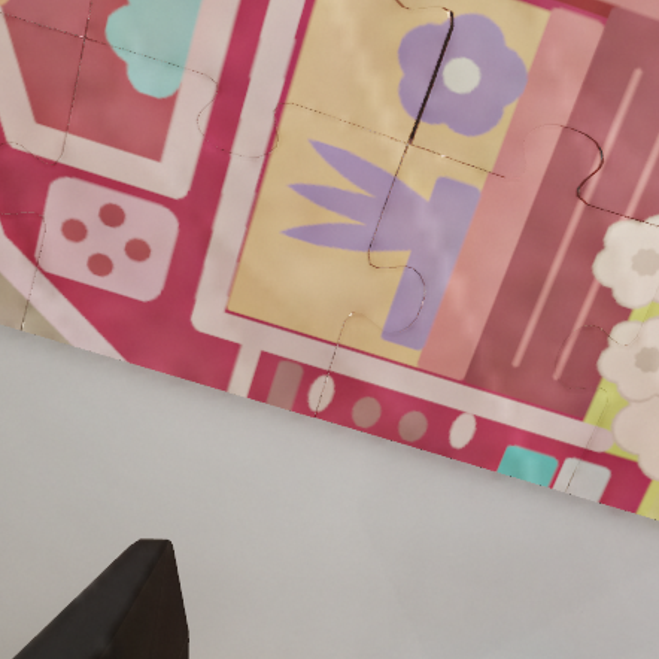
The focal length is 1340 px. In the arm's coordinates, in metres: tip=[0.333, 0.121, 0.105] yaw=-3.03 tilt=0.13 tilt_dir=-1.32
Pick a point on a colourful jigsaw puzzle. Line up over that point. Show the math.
Colourful jigsaw puzzle: pixel (650, 87)
Spot straight below the gripper: (490, 183)
Offset right in the picture ≈ 0.024 m
Offset up in the picture ≈ 0.015 m
Picture right, in the arm's axes = (cos(yaw), sin(yaw)) = (cos(-3.03), sin(-3.03)) = (-0.994, -0.111)
Picture up, in the arm's axes = (-sin(yaw), cos(yaw)) = (0.111, -0.994)
Move = offset right × picture right + offset up × picture up = 0.024 × (-0.994, -0.111) + 0.015 × (0.111, -0.994) = (-0.022, -0.018) m
Goal = tip + move = (0.333, 0.121) + (-0.022, -0.018) = (0.311, 0.103) m
Length of the move = √((-0.022)² + (-0.018)²) = 0.028 m
Lined up before the move (within 0.02 m)? 0.028 ≥ 0.02, so no
